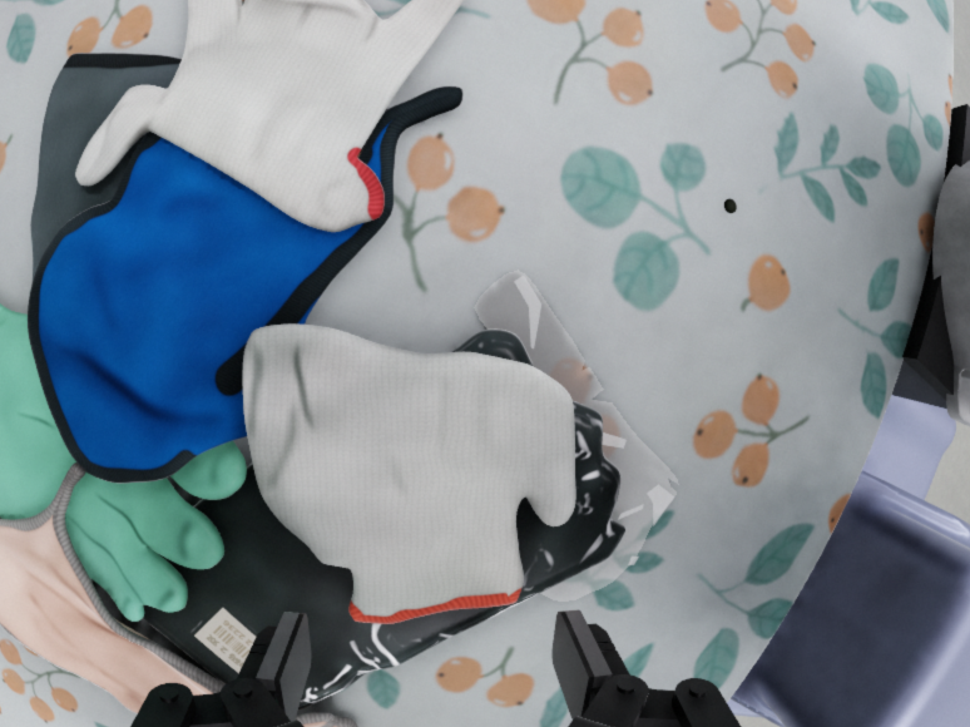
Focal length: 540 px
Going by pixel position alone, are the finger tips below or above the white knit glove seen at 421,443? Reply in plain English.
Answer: In the photo, the finger tips are below the white knit glove seen at 421,443.
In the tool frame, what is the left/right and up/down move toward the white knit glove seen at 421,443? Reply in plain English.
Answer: In the tool frame, pointing the fingers straight at the white knit glove seen at 421,443 calls for a shift of 0.1 inches left and 2.2 inches up.
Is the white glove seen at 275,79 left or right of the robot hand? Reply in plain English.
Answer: To line up with the white glove seen at 275,79, the gripper must shift left.
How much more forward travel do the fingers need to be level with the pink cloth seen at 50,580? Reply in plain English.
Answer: The along-axis distance from the fingertips to the pink cloth seen at 50,580 works out to 1.9 inches.
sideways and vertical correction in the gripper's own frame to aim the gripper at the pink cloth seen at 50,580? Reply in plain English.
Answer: The in-plane displacement from the gripper axis to the pink cloth seen at 50,580 amounts to 7.5 inches left and 1.1 inches down.
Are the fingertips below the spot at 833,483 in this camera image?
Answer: Yes.
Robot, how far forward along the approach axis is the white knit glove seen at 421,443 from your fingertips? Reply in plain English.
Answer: Along the gripper's pointing direction, the white knit glove seen at 421,443 lies ahead of the fingertips by 1.2 inches.
